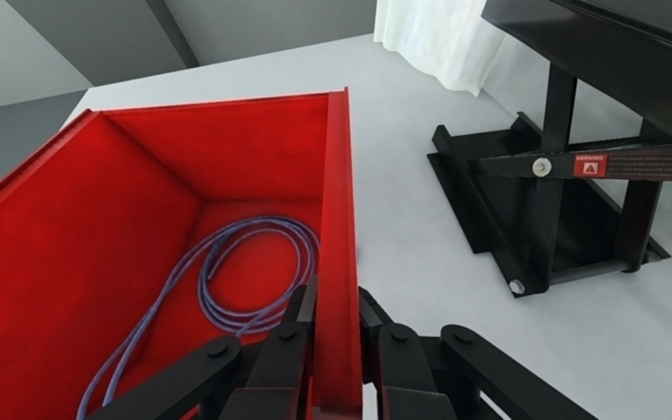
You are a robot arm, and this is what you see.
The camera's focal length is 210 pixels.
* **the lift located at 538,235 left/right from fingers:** 314 mm to the right
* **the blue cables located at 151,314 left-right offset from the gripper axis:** 130 mm to the left
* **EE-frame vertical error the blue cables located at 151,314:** 37 mm down
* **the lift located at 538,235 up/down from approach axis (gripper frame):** 30 mm down
